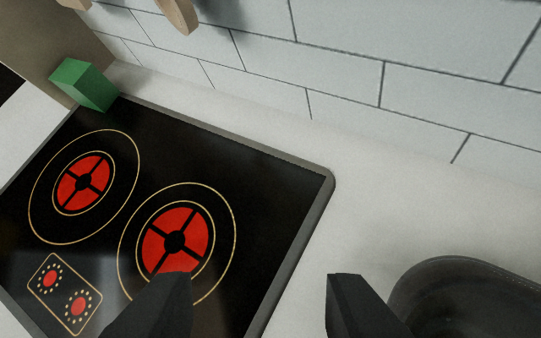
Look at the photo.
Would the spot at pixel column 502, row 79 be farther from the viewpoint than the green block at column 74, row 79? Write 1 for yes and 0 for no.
0

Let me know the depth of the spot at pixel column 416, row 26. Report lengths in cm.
roughly 12.2 centimetres

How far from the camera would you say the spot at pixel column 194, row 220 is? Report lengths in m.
roughly 0.211 metres

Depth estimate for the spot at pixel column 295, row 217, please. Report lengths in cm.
roughly 19.4 centimetres

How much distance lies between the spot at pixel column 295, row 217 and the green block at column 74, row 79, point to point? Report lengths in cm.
roughly 22.6 centimetres

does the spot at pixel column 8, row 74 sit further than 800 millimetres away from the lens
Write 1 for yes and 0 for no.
1

